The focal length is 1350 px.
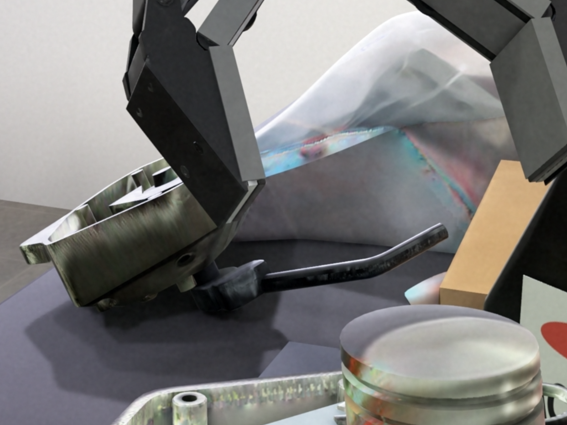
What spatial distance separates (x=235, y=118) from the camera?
327 millimetres

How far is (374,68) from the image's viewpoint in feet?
3.05

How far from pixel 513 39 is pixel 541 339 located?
192mm

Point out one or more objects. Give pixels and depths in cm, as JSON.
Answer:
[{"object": "grey crankcase cover", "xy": [146, 232], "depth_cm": 77.7}]

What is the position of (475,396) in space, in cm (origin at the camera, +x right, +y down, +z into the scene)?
(4.3, 4.1, 30.3)

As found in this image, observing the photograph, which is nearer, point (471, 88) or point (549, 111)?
point (549, 111)

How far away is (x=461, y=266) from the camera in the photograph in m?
0.69

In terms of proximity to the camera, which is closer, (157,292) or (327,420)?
(327,420)

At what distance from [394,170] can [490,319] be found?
57.7cm

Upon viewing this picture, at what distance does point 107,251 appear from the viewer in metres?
0.78

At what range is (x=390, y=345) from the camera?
0.32m

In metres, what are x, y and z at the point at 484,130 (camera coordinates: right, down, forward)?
(0.130, -0.053, 0.876)

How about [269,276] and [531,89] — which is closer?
[531,89]

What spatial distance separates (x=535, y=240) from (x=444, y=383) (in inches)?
9.44

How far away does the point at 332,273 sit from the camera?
0.77 meters

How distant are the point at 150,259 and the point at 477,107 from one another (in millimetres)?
245

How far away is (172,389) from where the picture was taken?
44.0 cm

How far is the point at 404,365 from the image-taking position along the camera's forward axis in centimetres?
30.8
